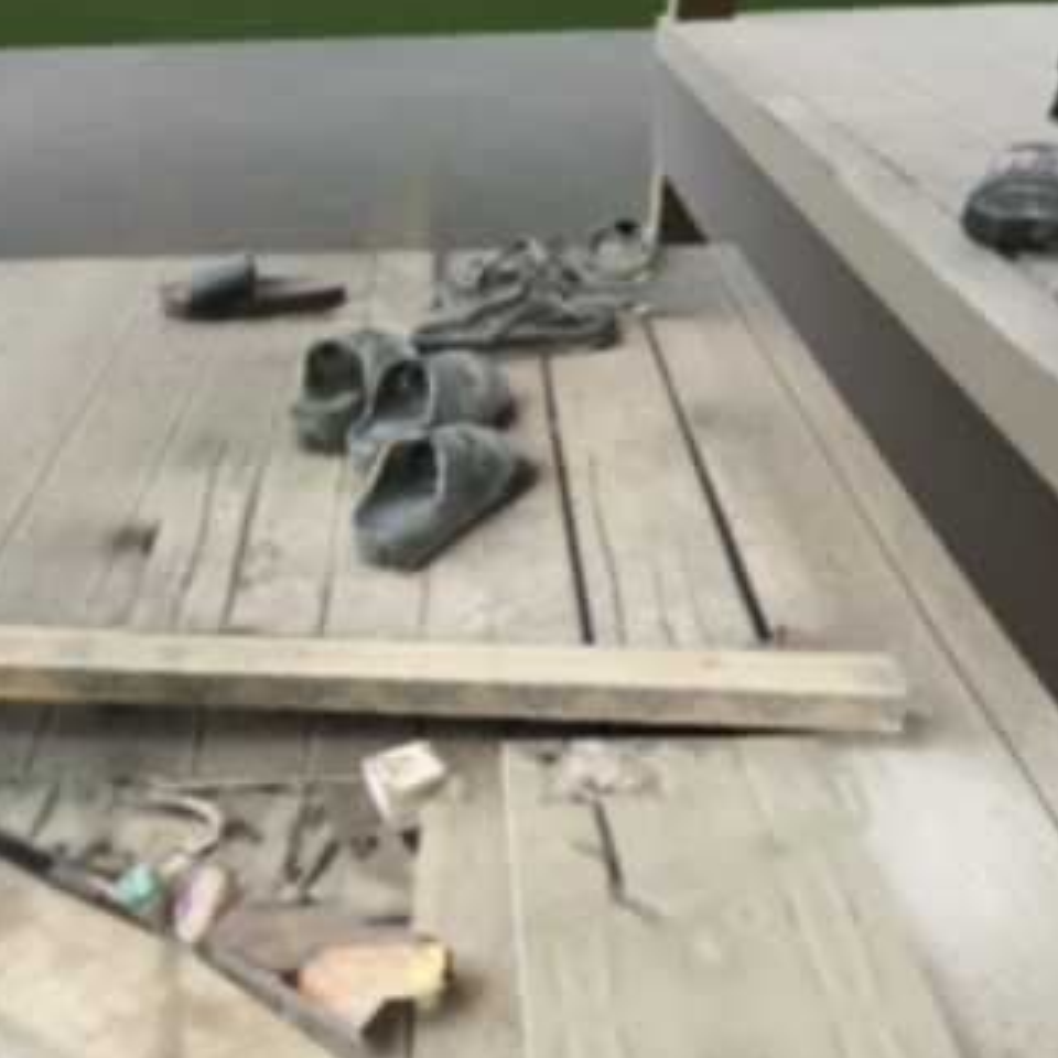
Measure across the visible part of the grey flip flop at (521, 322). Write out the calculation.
True size ~ 24.8 cm
Opposite edges: (410, 332), (617, 315)
Size in the image = sqrt((617 - 410)**2 + (332 - 315)**2) = 208 px
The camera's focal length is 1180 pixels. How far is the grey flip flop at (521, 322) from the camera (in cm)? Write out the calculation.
Depth = focal length * true size / size in the image = 1180 * 24.8 / 208 = 140.7 cm
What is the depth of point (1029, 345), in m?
0.823
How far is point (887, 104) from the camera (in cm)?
152.5
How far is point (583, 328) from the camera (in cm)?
139.5
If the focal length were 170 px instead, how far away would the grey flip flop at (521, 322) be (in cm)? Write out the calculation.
Depth = focal length * true size / size in the image = 170 * 24.8 / 208 = 20.3 cm
